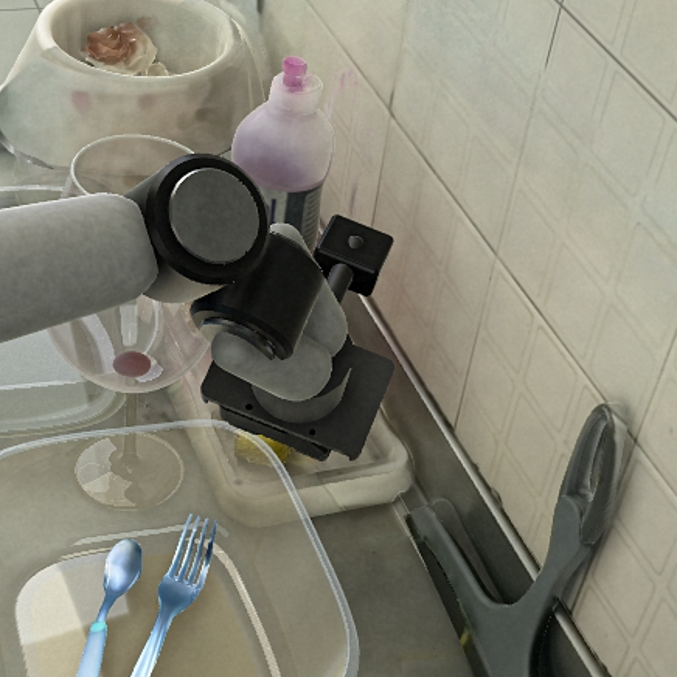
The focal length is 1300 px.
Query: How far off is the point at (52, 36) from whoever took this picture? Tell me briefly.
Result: From the viewpoint of this photo, the point at (52, 36) is 98.9 cm away.
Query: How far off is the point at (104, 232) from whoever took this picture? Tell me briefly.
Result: From the viewpoint of this photo, the point at (104, 232) is 59.8 cm away.
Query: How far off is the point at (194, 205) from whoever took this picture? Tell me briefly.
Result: From the viewpoint of this photo, the point at (194, 205) is 61.6 cm away.
